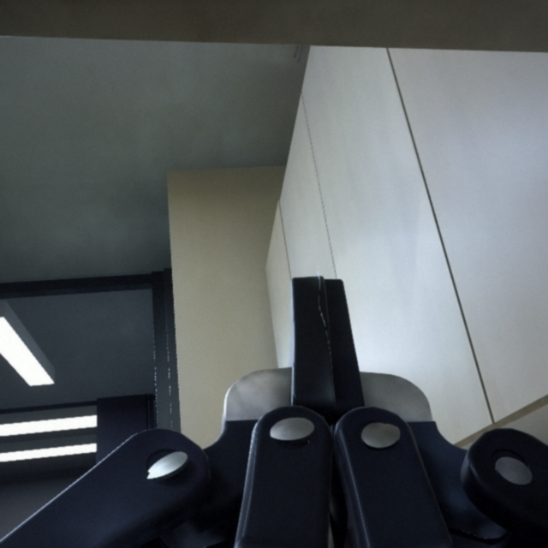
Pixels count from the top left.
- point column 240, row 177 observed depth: 204.0cm
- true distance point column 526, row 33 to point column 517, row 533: 9.2cm
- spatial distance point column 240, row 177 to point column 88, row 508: 199.6cm
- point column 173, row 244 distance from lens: 190.4cm
